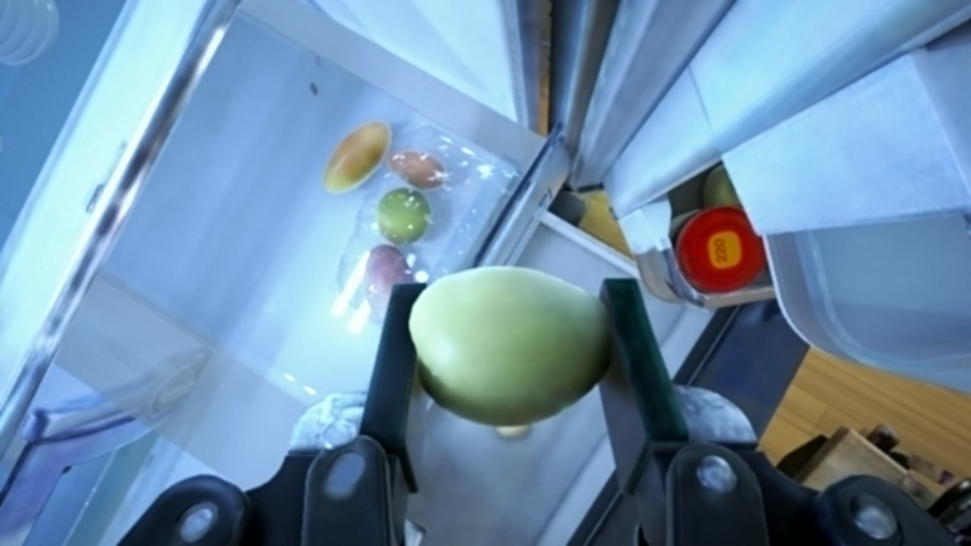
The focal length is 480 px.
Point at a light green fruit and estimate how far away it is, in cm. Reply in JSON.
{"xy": [477, 357], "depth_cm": 8.2}
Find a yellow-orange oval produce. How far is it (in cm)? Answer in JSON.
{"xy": [360, 156], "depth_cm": 47.6}
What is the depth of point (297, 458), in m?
0.075
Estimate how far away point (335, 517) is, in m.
0.064
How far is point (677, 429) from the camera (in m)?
0.075
